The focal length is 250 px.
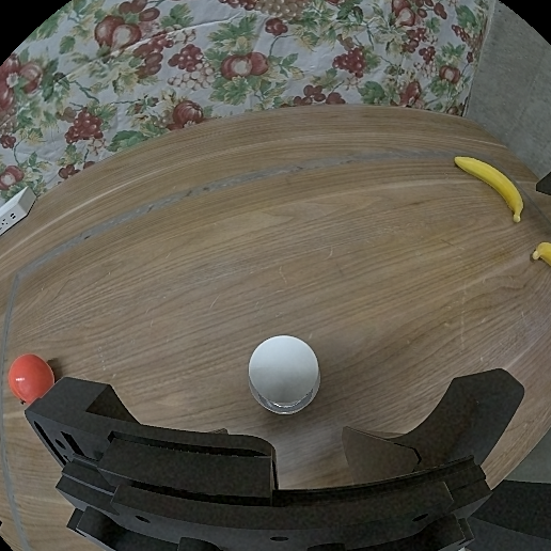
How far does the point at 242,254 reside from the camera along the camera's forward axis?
26.9 centimetres

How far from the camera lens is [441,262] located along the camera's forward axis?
0.256 metres

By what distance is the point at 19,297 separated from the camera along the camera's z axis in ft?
0.861

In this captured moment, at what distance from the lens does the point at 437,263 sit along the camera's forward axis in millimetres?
255

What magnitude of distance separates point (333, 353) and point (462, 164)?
44.1 centimetres

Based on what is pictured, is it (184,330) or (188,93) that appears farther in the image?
(188,93)

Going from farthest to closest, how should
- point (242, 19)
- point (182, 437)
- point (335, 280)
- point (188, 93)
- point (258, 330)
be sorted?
point (188, 93)
point (242, 19)
point (335, 280)
point (258, 330)
point (182, 437)

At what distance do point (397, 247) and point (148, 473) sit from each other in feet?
0.973

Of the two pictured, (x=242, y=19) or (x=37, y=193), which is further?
(x=37, y=193)

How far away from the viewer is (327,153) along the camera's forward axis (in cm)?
37.8

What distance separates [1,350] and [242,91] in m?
0.652

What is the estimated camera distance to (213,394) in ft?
0.632

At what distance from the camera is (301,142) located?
400 mm

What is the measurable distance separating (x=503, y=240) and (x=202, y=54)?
615mm

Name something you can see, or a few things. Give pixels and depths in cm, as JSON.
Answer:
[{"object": "yellow banana", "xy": [498, 177], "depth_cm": 32.5}, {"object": "white power outlet box", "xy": [24, 202], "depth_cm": 37.0}]

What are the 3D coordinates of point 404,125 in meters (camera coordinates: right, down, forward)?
(0.288, -0.354, 0.466)

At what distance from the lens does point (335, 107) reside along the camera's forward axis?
507mm

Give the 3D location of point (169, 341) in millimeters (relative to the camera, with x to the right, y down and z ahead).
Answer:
(-101, 60, 220)
